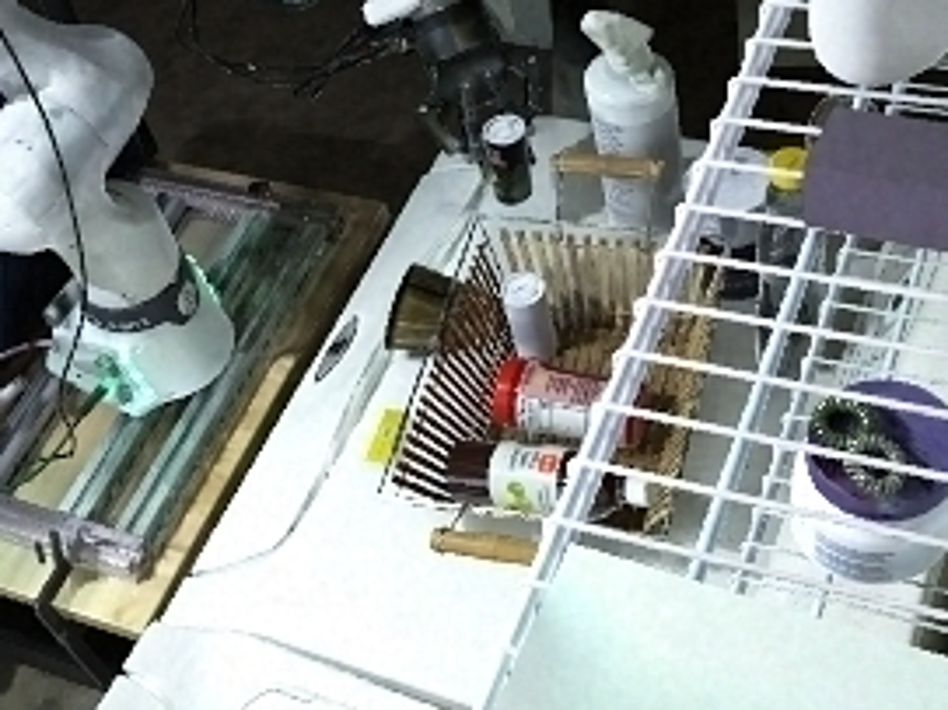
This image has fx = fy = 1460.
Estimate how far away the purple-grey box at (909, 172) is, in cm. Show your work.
Actual size ≈ 4.8 cm
Edge pixels: (896, 244), (919, 119)
Apparent size = √((919 − 896)² + (244 − 119)²) = 127 px
Depth = focal length × actual size ÷ apparent size = 1460 × 4.8 ÷ 127 = 55.2 cm
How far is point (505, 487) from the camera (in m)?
1.277
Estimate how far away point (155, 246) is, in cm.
148.4
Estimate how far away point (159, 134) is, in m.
3.168
